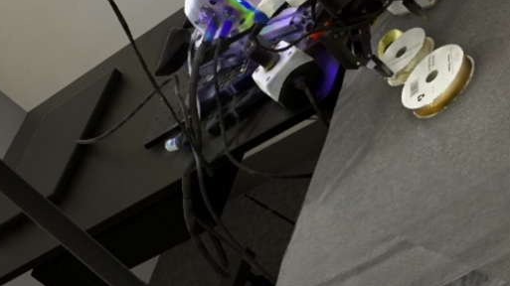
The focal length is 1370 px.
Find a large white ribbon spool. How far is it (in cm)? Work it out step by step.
Position in the image: (436, 70)
Edge pixels: (411, 109), (464, 52)
Span in the image = sqrt((464 - 411)^2 + (109 - 52)^2) = 78 px
True span: about 9.4 cm
Distance from the camera = focal length * true span / span in the image = 1370 * 9.4 / 78 = 165.1 cm
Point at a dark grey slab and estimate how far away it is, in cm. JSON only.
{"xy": [54, 176], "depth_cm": 253.6}
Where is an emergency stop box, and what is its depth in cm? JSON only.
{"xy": [273, 74], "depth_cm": 196.6}
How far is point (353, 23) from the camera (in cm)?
171.9
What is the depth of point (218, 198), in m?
2.428
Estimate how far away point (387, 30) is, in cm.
192.3
